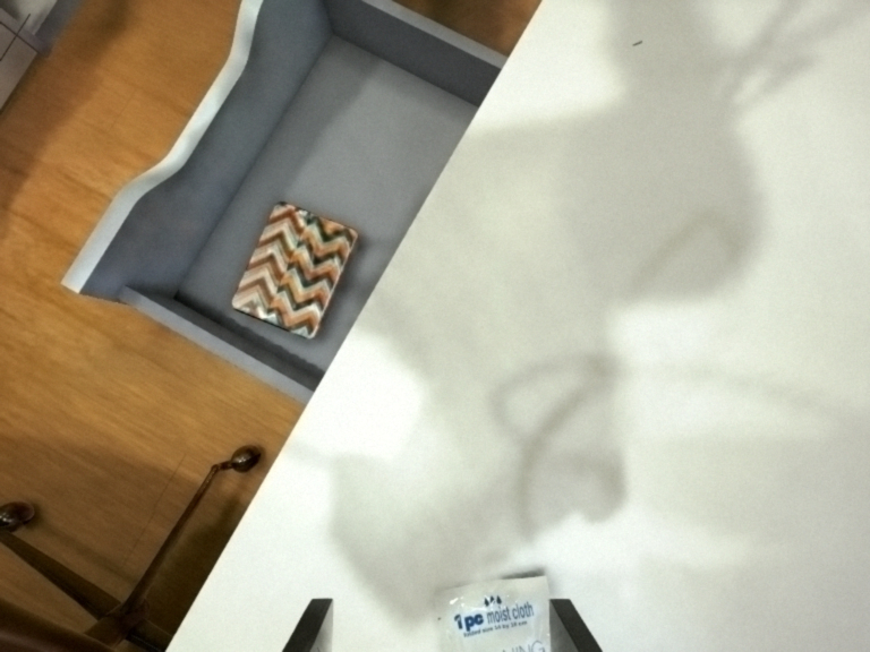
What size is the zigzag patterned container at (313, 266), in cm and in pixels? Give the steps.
Real span ≈ 10.4 cm
Edges: (272, 324), (319, 215)
Apparent span = √((319 − 272)² + (324 − 215)²) = 119 px
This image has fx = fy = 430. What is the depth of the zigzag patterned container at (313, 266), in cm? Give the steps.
Distance = focal length × real span / apparent span = 430 × 10.4 / 119 = 37.6 cm
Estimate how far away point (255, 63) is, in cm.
34.3
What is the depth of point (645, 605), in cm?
22.2
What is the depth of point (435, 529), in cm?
22.7
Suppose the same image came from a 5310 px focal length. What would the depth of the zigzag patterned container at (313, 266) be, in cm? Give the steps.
Distance = focal length × real span / apparent span = 5310 × 10.4 / 119 = 464.1 cm
